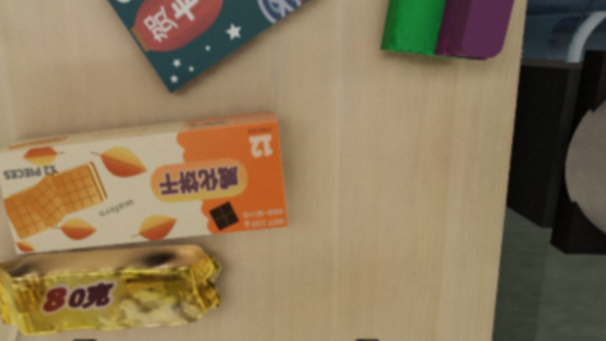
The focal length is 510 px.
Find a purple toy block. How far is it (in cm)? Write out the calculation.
Pixel: (472, 32)
Edge pixels: (445, 3), (509, 16)
Span in pixels = sqrt((509 - 445)**2 + (16 - 3)**2) = 65 px
Actual span ~ 4.7 cm
Depth = focal length * actual span / span in pixels = 510 * 4.7 / 65 = 36.9 cm
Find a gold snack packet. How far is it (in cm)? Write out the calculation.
Pixel: (77, 302)
Edge pixels: (104, 250), (110, 330)
Span in pixels = sqrt((110 - 104)**2 + (330 - 250)**2) = 80 px
Actual span ~ 7.0 cm
Depth = focal length * actual span / span in pixels = 510 * 7.0 / 80 = 44.6 cm
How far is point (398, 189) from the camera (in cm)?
45.1
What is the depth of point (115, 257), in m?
0.45
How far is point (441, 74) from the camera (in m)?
0.42
